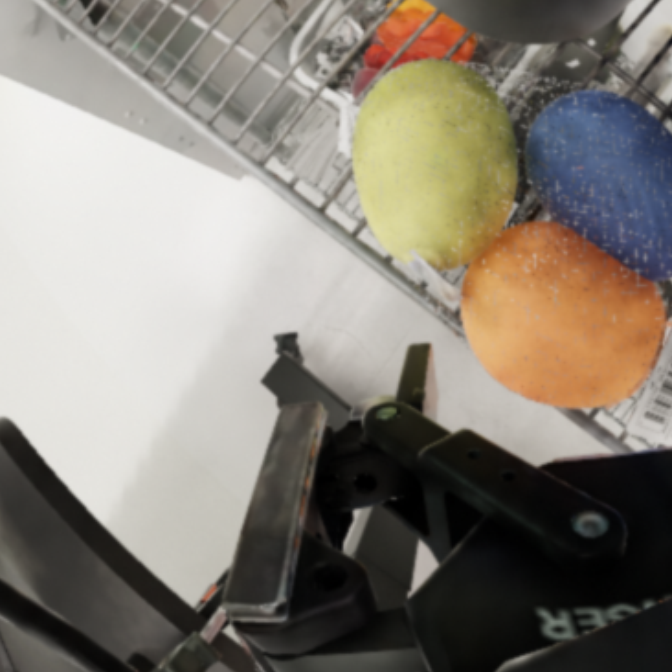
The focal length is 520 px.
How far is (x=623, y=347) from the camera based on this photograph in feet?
0.53

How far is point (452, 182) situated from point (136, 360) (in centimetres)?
108.0

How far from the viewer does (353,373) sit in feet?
3.29

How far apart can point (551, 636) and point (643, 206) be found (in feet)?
0.48

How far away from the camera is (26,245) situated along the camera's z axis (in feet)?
3.89

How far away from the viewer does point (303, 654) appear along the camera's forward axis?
0.07m

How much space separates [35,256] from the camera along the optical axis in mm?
1180

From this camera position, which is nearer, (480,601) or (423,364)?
(480,601)

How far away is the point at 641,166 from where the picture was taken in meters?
0.15

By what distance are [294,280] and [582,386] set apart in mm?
869

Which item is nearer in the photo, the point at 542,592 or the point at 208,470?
the point at 542,592

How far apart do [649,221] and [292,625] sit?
0.16 metres

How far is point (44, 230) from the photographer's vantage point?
116.6 cm

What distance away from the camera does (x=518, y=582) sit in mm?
69

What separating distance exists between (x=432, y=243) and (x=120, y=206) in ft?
3.61

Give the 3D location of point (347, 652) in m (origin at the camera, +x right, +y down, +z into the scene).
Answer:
(-0.001, 0.049, 0.071)

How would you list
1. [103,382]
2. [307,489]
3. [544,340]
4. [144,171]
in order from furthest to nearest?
1. [103,382]
2. [144,171]
3. [544,340]
4. [307,489]

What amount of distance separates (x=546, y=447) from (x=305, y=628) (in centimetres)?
96.2

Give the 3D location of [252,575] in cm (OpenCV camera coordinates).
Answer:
(-1.4, 3.6, 7.4)

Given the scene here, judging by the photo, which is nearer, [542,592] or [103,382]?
[542,592]

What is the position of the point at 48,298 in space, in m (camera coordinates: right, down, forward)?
(-0.730, -0.088, 1.178)

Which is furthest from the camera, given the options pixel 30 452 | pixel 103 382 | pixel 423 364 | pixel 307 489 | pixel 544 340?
pixel 103 382

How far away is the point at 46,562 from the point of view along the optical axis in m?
0.26
